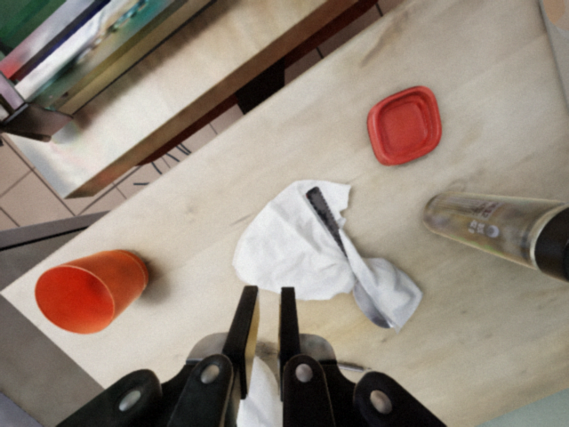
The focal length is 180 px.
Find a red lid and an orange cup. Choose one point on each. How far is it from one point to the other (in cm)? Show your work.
Red lid: pixel (399, 120), depth ~ 17.5 cm
Orange cup: pixel (84, 309), depth ~ 19.0 cm
Offset in the image plane ~ 38.6 cm
Depth offset = 19.0 - 17.5 = 1.5 cm
Distance = sqrt(offset in the image plane**2 + depth offset**2) = sqrt(38.6**2 + 1.5**2) = 38.6 cm
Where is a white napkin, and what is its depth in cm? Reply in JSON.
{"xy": [276, 247], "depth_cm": 19.6}
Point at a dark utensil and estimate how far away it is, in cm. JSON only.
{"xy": [331, 224], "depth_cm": 19.2}
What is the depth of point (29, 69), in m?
0.18
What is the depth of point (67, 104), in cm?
20.2
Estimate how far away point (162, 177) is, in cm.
19.0
